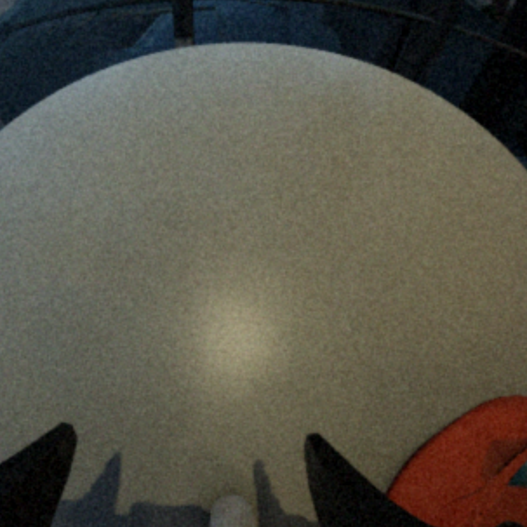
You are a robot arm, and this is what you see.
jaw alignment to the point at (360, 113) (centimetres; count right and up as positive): +18.9, +16.1
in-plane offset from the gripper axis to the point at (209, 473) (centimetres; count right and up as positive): +0.5, -10.5
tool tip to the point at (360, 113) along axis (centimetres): 30.5
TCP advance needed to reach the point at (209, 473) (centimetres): 5.9
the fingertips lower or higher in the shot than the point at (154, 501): higher
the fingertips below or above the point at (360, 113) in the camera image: below
